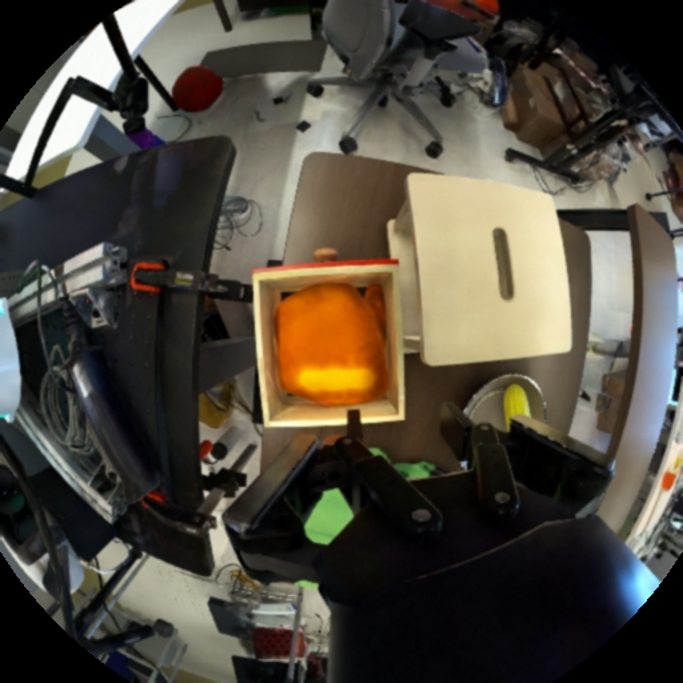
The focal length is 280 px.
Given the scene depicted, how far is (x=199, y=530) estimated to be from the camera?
0.721ft

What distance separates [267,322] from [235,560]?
1542 millimetres

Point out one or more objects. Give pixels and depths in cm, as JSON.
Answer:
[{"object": "black cylinder", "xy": [92, 391], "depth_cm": 20.1}]

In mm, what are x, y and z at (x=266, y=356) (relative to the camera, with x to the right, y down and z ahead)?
(-61, 12, 217)

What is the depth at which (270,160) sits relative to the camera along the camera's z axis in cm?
94.1

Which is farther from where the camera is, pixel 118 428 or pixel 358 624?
pixel 118 428

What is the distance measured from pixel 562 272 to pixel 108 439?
468mm

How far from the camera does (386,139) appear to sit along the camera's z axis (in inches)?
37.03

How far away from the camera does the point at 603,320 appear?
1010mm

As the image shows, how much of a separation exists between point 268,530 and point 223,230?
1.115 metres

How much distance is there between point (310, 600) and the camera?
3.610 feet

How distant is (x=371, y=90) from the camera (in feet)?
3.007

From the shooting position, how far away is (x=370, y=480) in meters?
0.082

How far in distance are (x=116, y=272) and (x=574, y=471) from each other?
14.96 inches

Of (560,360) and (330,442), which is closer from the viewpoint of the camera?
(330,442)

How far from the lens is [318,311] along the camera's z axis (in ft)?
0.762

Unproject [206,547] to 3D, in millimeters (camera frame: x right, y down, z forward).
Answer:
(-184, 280, 270)

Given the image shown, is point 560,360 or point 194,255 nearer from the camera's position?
point 194,255
